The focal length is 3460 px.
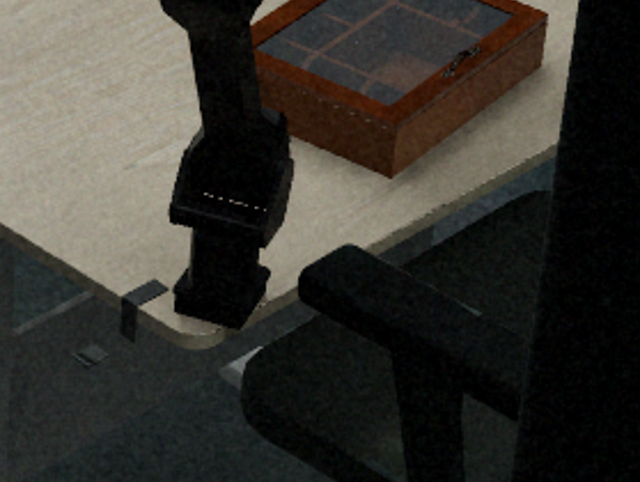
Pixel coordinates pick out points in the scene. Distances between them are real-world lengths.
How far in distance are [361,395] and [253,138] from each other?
14.31 inches

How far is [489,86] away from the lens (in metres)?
3.165

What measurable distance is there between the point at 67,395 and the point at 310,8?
1.498ft

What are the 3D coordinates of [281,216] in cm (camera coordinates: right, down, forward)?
(-3.2, -2.0, 283.0)

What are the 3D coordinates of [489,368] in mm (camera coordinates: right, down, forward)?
(133, 100, 2710)

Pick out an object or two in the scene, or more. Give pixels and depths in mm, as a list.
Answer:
- brown wooden compartment box [418, 74]: 3111 mm

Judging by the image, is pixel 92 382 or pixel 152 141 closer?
pixel 152 141

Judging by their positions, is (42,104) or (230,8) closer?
(230,8)

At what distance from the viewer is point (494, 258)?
3.246m

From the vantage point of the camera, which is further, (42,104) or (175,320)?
(42,104)

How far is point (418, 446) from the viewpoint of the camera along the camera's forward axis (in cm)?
287.9

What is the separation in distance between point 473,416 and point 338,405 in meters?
0.119

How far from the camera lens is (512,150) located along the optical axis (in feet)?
10.243

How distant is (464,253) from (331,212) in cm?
26.9

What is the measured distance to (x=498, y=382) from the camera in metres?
2.702

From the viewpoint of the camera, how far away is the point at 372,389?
3057mm

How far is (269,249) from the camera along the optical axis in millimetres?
2957

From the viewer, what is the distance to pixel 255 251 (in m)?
2.834
